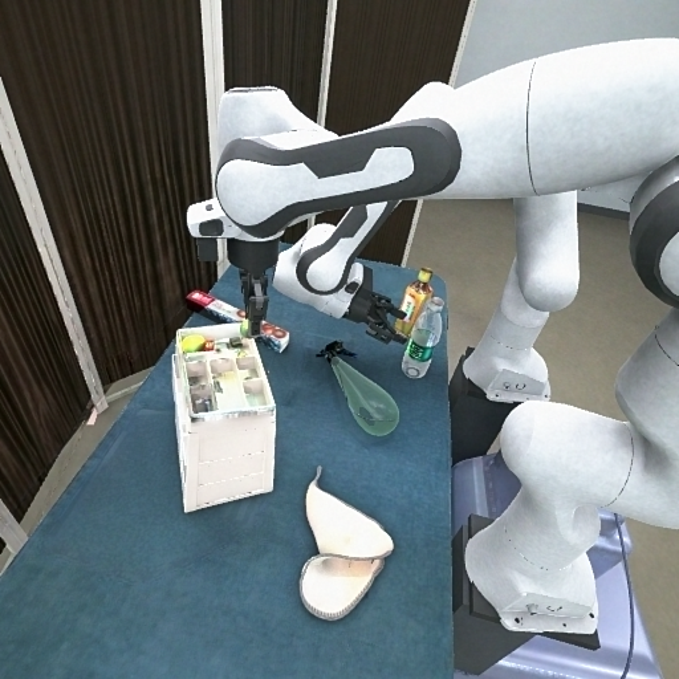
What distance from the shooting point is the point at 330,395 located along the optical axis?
40.34 inches

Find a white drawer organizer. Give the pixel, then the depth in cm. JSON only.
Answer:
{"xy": [235, 390], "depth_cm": 72.2}

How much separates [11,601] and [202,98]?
1322mm

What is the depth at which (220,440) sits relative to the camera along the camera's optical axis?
68.2 centimetres

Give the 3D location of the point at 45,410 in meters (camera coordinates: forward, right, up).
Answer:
(1.383, -0.937, -0.226)

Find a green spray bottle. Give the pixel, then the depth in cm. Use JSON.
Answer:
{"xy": [368, 394], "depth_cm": 92.7}

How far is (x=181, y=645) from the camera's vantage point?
629mm

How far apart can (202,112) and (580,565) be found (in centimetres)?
149.7

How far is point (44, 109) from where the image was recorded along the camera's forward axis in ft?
3.640

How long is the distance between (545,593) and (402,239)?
73.46 inches

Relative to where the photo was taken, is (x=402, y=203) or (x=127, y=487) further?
(x=402, y=203)

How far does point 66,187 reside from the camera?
4.081ft

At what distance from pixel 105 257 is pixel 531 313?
1.304m

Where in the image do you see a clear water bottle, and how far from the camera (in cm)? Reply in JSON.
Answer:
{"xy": [426, 322], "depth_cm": 98.9}

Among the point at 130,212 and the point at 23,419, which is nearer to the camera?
the point at 23,419

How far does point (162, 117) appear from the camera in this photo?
4.241ft

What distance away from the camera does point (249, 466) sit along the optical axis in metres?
0.749

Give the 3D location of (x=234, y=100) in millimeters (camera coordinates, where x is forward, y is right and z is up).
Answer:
(491, -119, 271)

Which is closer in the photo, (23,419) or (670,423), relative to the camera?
(670,423)

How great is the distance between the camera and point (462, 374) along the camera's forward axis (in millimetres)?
1143
